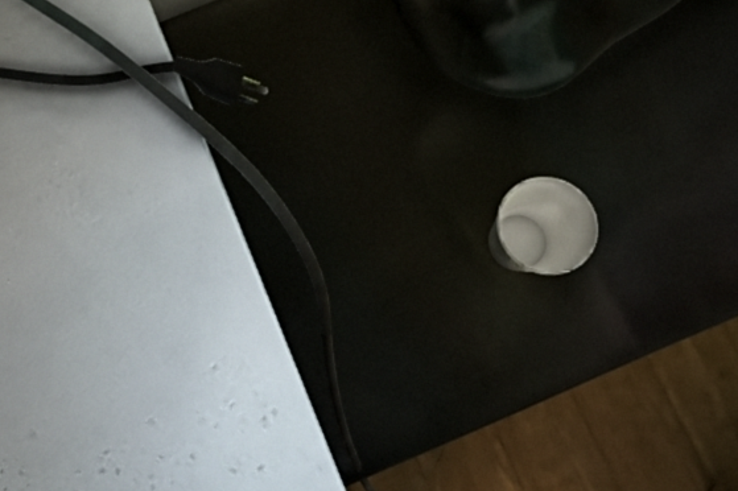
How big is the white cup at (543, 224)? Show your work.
True size ≈ 9.0 cm
Opposite edges: (496, 218), (598, 233)
Size in the image = √((598 - 496)² + (233 - 218)²) = 103 px
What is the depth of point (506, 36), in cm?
77.3
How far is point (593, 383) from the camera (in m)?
1.30
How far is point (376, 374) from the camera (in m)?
0.82
